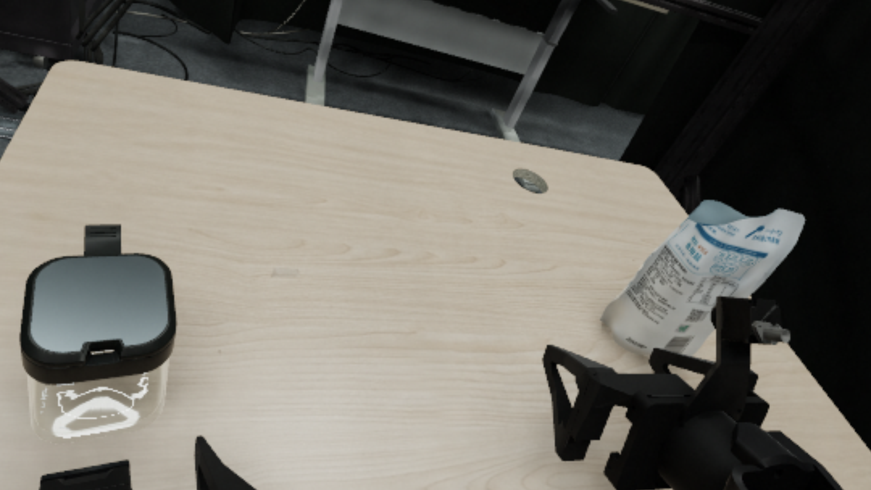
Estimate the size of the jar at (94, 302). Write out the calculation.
Real size ≈ 12.5 cm
Edges: (87, 225), (108, 435)
Size in the image = √((108 − 87)² + (435 − 225)²) = 211 px
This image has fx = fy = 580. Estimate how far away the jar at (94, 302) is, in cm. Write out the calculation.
Distance from the camera = focal length × real size / size in the image = 580 × 12.5 / 211 = 34.4 cm
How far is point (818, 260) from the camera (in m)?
1.58
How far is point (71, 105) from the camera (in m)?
0.56
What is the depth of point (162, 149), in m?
0.56
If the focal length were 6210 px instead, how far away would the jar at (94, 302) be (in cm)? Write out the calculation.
Distance from the camera = focal length × real size / size in the image = 6210 × 12.5 / 211 = 367.9 cm
